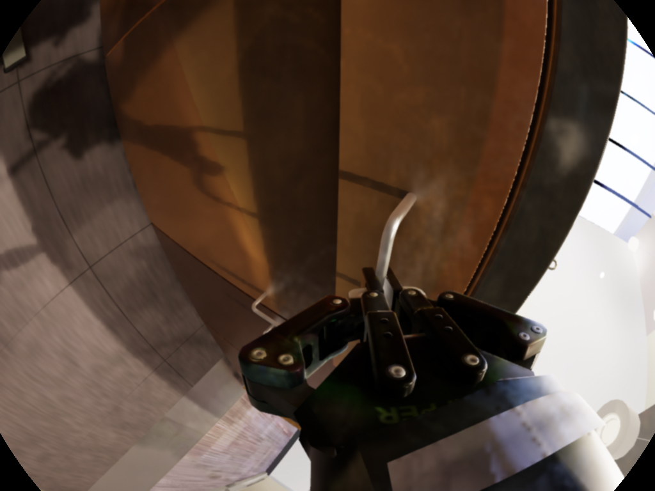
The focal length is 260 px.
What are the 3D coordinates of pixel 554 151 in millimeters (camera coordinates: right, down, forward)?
(111, -46, 87)

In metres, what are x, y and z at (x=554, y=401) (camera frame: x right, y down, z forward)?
(0.039, 0.027, 0.027)

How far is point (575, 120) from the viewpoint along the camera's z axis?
72mm

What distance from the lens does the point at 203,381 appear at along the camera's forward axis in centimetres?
124.3

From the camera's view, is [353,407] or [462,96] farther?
[462,96]

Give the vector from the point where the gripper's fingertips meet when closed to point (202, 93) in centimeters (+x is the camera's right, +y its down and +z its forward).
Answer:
(-17.4, -19.7, 6.9)

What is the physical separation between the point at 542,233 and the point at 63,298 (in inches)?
40.99

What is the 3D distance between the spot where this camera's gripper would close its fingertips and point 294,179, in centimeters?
12.5

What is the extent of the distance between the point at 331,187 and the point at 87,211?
0.773 m

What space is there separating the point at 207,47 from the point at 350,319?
28.6 centimetres

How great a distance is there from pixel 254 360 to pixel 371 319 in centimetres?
4.5

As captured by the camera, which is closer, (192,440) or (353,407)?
(353,407)

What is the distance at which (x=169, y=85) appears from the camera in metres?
0.263

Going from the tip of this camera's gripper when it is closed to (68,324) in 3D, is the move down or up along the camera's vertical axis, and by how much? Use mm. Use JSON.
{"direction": "down", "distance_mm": 239}

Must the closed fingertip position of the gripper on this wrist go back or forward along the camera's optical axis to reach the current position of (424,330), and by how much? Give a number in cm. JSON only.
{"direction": "back", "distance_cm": 7.7}

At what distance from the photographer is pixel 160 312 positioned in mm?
885

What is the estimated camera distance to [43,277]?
42.8 centimetres

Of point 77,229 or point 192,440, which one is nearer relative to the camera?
point 77,229

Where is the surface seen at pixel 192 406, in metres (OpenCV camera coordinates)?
(-0.814, 0.967, 1.208)

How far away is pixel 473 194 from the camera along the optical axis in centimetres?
12.6

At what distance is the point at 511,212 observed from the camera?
11.9 centimetres

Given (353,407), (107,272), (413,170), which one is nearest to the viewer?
(353,407)

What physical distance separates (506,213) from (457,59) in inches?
3.64

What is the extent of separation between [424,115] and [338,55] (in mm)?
81

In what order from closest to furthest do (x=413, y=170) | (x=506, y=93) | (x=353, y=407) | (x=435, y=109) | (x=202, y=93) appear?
(x=353, y=407) → (x=506, y=93) → (x=435, y=109) → (x=413, y=170) → (x=202, y=93)

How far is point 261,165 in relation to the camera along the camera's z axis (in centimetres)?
25.1

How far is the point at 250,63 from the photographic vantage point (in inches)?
7.25
